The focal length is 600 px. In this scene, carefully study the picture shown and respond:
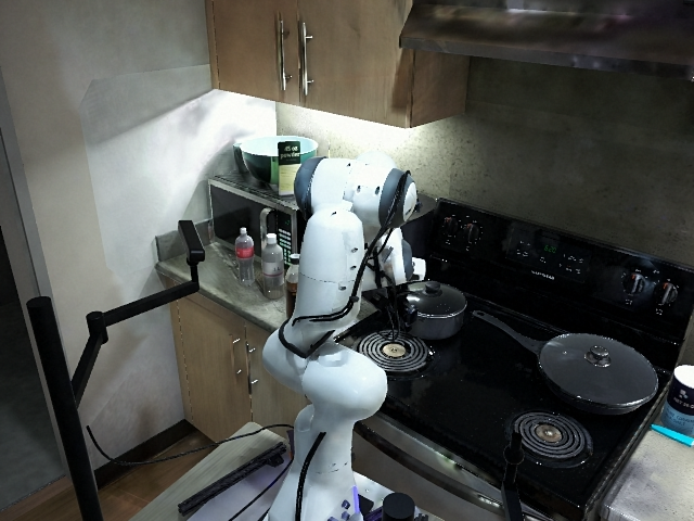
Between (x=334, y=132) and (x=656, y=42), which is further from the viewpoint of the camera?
(x=334, y=132)

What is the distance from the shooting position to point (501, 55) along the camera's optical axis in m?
1.228

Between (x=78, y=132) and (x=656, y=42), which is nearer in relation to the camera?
(x=656, y=42)

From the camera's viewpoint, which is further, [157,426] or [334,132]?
[157,426]

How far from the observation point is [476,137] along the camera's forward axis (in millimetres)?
1823

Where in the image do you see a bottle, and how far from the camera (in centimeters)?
(274, 258), 188.8 centimeters

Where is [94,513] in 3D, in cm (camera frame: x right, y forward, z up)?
(-46.6, 110.3, -46.8)

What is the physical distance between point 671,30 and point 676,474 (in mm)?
913

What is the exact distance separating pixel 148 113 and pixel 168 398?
1164 millimetres

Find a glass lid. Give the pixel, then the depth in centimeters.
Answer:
(594, 370), 138.5 centimeters

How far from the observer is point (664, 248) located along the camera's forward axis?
155.9cm

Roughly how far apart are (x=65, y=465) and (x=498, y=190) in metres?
1.942

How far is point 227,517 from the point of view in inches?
48.03

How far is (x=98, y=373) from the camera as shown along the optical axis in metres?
2.171

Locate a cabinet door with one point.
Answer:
(248, 25)

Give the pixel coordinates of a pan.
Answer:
[534, 345]

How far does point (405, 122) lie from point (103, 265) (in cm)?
115.0

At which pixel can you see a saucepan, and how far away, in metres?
(452, 327), 1.621 metres

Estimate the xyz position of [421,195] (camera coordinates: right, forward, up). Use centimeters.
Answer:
(24.7, 198.4, 21.5)

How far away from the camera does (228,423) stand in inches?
89.99

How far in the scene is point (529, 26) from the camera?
4.097ft

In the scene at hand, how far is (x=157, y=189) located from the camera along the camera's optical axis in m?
2.109
